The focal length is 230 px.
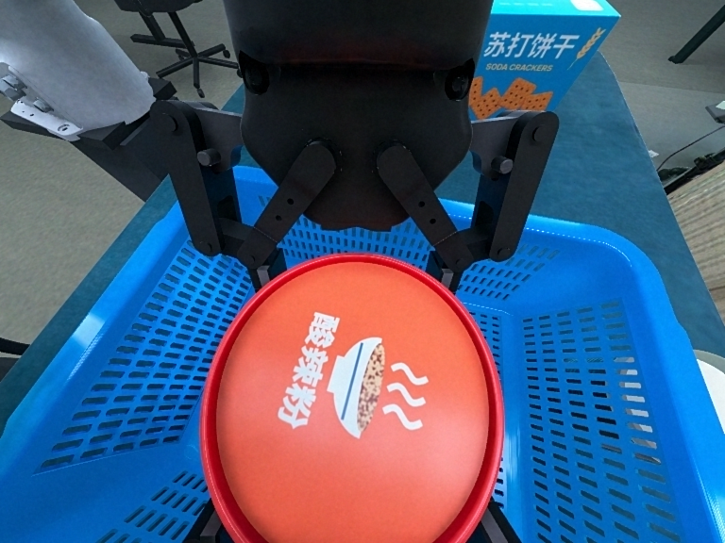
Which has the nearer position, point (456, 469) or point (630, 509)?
point (456, 469)

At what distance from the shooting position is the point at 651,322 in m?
0.137

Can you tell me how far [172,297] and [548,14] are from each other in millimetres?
471

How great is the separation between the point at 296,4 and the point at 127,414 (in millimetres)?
237

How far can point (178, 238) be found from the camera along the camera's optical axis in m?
0.169

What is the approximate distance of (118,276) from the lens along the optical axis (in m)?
0.150

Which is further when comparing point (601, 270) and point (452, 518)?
point (601, 270)

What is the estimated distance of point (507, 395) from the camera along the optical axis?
0.684 feet

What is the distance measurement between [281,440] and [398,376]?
0.051 m

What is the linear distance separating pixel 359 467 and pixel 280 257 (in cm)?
10.2

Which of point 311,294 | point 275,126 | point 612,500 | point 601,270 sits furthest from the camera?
point 601,270

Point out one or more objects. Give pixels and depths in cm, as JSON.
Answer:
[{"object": "blue basket", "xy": [591, 257], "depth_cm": 17.0}]

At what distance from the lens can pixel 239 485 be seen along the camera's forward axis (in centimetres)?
8.0

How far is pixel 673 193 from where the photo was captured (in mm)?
868

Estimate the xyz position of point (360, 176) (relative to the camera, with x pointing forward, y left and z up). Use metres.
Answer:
(0.086, 0.001, 0.036)

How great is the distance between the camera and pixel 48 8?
0.896ft

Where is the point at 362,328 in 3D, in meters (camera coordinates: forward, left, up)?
(0.104, 0.000, -0.026)

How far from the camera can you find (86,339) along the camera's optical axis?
0.132 metres
